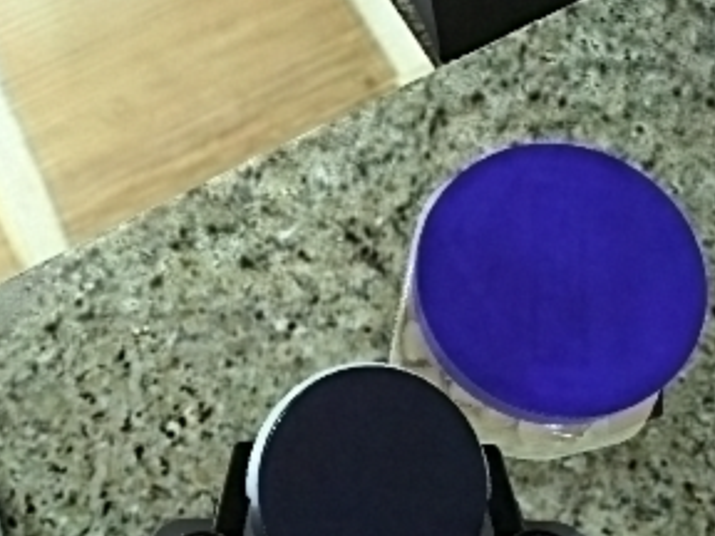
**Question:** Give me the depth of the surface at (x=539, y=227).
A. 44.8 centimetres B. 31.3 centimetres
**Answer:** B. 31.3 centimetres

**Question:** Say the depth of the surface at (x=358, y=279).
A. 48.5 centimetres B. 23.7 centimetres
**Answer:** A. 48.5 centimetres

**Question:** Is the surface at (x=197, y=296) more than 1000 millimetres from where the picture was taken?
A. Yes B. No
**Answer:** B. No

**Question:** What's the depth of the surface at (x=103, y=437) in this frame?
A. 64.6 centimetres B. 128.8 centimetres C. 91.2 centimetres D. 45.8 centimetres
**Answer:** D. 45.8 centimetres

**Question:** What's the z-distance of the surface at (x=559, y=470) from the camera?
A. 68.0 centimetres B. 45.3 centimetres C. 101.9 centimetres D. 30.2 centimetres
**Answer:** B. 45.3 centimetres

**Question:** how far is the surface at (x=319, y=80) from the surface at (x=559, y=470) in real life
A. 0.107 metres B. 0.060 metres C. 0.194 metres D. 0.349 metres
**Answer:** D. 0.349 metres

